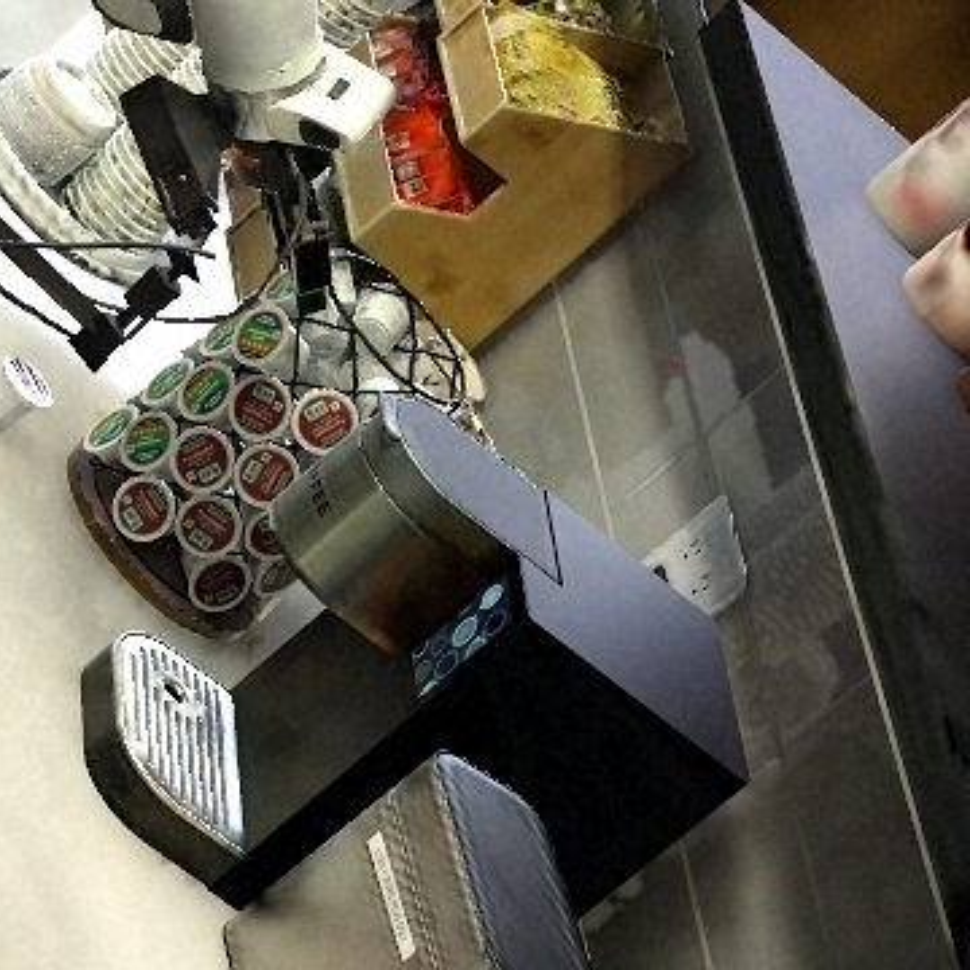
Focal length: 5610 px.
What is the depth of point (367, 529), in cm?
398.6
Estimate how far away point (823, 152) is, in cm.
400.2
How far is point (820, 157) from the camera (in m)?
3.988
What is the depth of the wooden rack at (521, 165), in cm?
476.1
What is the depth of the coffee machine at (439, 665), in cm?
415.5
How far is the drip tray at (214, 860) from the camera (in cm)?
427.8
